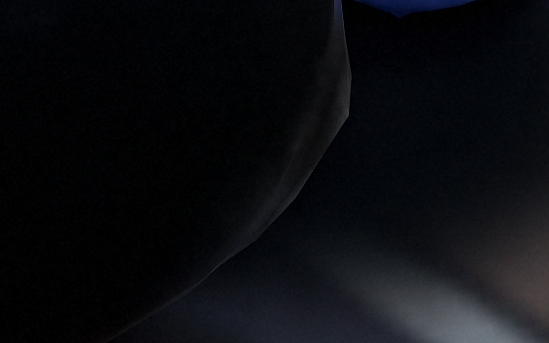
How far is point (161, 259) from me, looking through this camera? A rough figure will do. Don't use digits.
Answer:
fifty-nine centimetres
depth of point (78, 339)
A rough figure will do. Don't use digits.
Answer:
sixty centimetres
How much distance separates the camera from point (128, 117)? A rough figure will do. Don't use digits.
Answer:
fifty-seven centimetres
